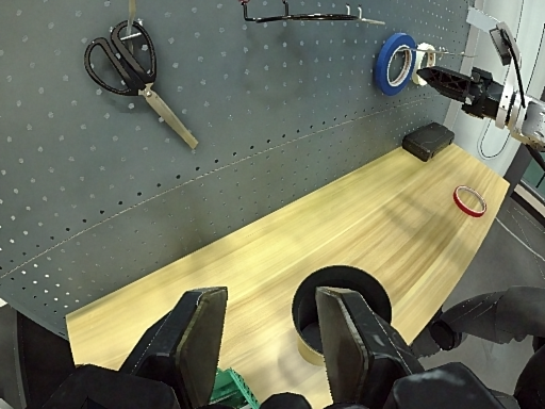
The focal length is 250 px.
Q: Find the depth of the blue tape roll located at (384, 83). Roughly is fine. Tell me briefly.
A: From the lens, the blue tape roll located at (384, 83) is about 36 centimeters away.
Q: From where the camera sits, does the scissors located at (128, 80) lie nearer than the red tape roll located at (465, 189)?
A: yes
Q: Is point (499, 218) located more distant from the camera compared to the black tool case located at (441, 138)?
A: yes
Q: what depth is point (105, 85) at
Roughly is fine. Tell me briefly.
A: Point (105, 85) lies at roughly 15 centimeters from the camera.
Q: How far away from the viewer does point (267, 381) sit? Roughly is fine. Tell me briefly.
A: The distance from the camera to point (267, 381) is 24 centimeters.
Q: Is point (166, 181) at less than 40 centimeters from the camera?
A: yes
